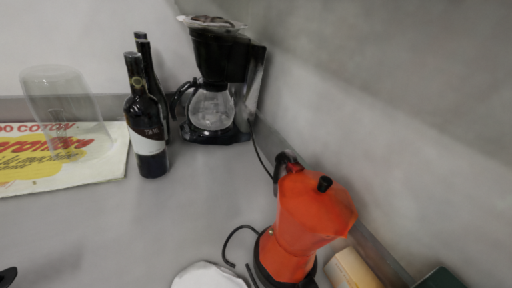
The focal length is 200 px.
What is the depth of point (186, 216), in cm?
44.6
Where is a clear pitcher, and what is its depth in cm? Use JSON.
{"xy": [51, 89], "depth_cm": 40.4}
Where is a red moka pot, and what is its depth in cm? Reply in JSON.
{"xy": [315, 209], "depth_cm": 24.0}
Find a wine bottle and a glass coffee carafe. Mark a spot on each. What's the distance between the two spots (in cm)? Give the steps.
Wine bottle: pixel (146, 111), depth ≈ 40.2 cm
Glass coffee carafe: pixel (207, 107), depth ≈ 60.1 cm
Gap in the image plane ≈ 8.9 cm
Depth gap = 60.1 - 40.2 = 19.9 cm
Straight-line distance = √(gap in the image plane² + depth gap²) = √(8.9² + 19.9²) = 21.8 cm
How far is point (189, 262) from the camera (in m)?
0.374
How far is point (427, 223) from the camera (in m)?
0.286
